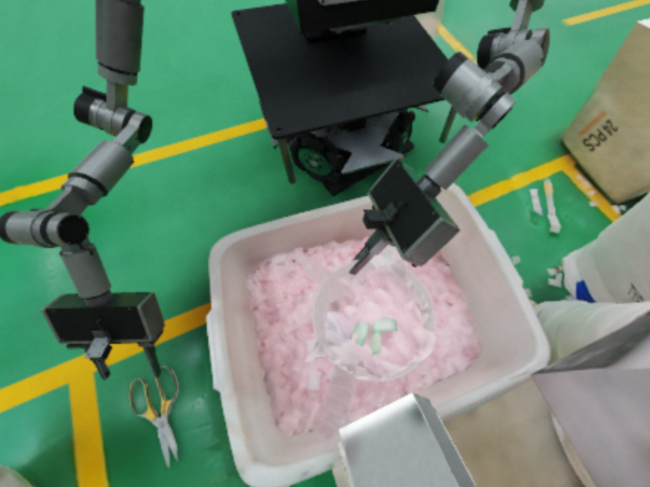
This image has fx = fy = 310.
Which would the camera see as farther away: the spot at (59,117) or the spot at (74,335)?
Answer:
the spot at (59,117)
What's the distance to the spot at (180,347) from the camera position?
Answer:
32.9 inches
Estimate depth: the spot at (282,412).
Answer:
23.5 inches
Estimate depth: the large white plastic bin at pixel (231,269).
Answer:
24.4 inches
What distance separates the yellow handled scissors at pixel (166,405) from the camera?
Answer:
30.4 inches
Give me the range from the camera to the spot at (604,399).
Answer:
9.3 inches
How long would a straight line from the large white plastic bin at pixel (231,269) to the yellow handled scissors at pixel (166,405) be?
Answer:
15.5 inches
